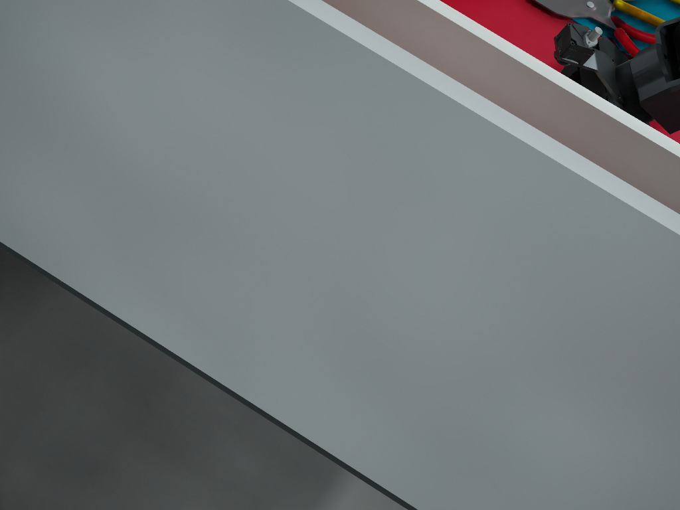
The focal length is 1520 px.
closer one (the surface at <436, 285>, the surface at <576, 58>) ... The surface at <436, 285>.
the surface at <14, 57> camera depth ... 1071 mm.
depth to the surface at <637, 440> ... 1005 mm.
